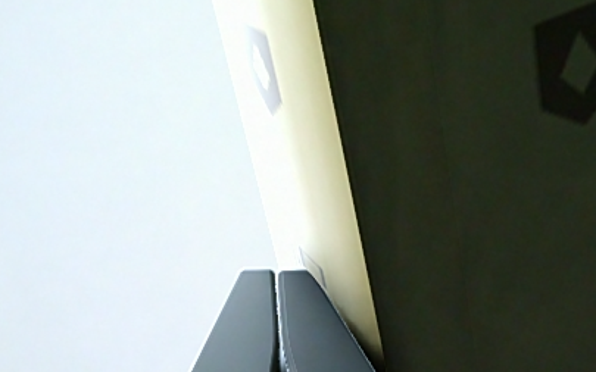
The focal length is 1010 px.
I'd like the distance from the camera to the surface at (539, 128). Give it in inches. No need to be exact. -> 4
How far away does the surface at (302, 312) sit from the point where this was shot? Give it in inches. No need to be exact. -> 4
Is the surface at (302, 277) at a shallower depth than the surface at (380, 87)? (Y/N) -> N.
